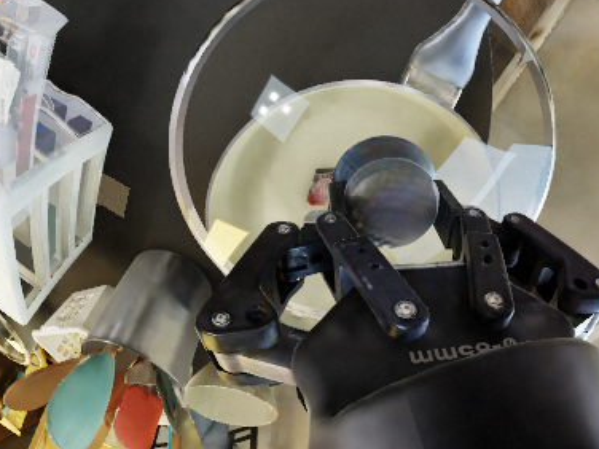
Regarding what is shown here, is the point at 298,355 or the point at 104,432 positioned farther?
the point at 104,432

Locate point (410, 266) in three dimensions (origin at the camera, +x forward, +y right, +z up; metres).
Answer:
(0.098, 0.036, -0.014)

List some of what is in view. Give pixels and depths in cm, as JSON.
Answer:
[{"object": "mint-green utensil", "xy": [85, 413], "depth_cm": 16.8}]

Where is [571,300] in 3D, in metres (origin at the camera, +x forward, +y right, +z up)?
(0.071, 0.085, -0.025)

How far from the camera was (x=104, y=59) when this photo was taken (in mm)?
260

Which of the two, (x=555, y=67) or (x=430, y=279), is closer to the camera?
(x=430, y=279)

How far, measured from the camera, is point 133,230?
0.375 m

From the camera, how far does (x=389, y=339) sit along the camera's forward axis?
72mm

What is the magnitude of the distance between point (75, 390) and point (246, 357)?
197 millimetres

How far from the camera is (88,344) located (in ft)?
0.971

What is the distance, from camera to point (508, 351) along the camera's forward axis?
0.122ft

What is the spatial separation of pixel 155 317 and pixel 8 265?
6.42 inches

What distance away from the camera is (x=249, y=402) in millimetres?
503

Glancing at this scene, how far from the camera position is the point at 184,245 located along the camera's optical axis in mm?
382

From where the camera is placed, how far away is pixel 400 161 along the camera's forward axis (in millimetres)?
138

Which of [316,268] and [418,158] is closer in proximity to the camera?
[316,268]

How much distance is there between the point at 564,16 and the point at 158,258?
51.49 inches

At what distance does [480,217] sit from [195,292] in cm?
33.8
